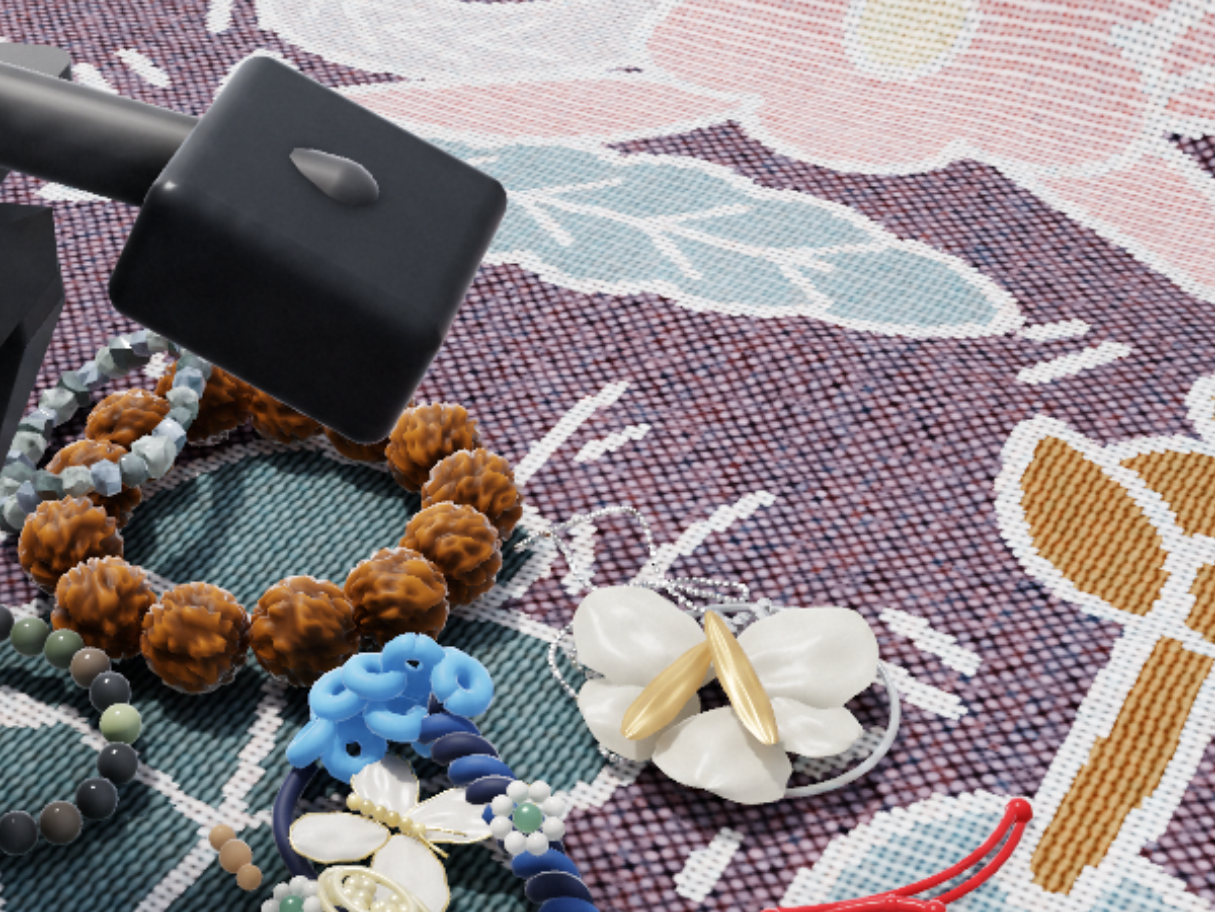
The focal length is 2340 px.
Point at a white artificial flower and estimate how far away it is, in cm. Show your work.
Location: (651, 643)
Edges: (585, 684), (850, 711)
Apparent size = √((850 − 585)² + (711 − 684)²) = 266 px
Actual size ≈ 4.8 cm
Depth = focal length × actual size ÷ apparent size = 2340 × 4.8 ÷ 266 = 42.2 cm
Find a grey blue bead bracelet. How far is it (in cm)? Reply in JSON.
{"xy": [183, 398], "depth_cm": 47.8}
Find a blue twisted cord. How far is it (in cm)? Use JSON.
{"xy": [428, 718], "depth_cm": 41.2}
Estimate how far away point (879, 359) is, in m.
0.519
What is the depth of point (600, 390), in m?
0.521
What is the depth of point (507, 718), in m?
0.435
